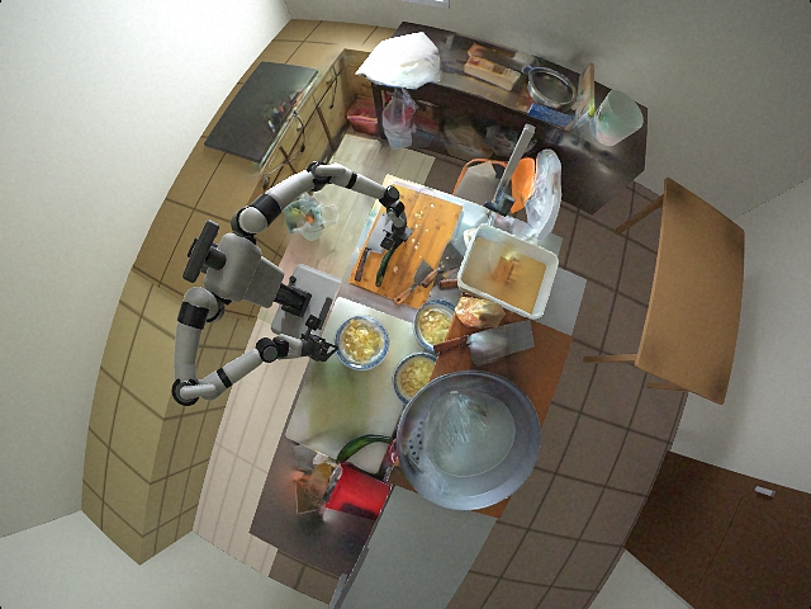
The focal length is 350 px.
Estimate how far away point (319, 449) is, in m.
1.34
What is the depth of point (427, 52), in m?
1.61
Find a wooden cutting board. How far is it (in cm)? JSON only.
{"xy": [434, 236], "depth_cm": 146.4}
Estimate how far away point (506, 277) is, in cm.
111.9
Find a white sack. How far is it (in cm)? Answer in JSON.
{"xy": [402, 70], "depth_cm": 160.9}
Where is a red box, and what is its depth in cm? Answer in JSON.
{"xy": [349, 478], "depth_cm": 127.5}
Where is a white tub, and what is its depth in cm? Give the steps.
Pixel: (492, 264)
Endpoints: (465, 253), (551, 289)
Span in pixels = sqrt((551 - 465)^2 + (289 - 253)^2) = 93 px
True span ≈ 29.8 cm
Distance = focal length * true span / span in pixels = 350 * 29.8 / 93 = 112.2 cm
